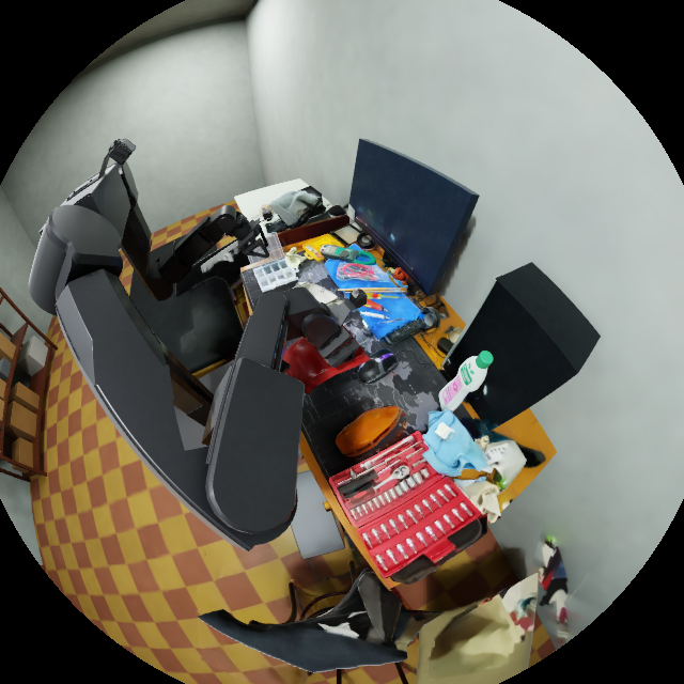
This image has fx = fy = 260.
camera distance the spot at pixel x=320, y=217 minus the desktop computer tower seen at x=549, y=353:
72.9 centimeters
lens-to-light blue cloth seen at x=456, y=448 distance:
53.3 centimeters
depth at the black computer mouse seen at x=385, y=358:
66.8 centimeters
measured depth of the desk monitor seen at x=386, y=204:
73.9 centimeters
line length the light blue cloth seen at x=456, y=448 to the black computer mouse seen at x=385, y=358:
29.3 centimeters
